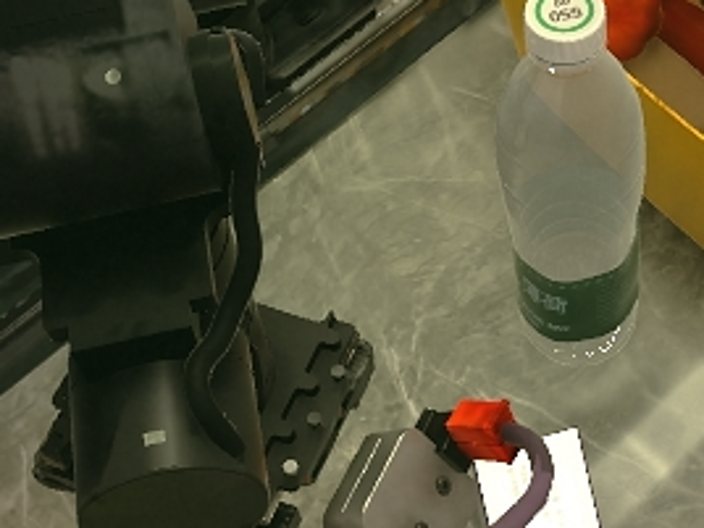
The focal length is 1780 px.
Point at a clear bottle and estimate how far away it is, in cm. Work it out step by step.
Location: (579, 256)
Edges: (504, 202), (640, 202)
Apparent size = 640 − 504 = 136 px
True size ≈ 5.8 cm
Depth = focal length × true size / apparent size = 1780 × 5.8 / 136 = 75.9 cm
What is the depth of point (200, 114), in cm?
50.9
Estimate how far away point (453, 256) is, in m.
0.90
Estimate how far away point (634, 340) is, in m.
0.86
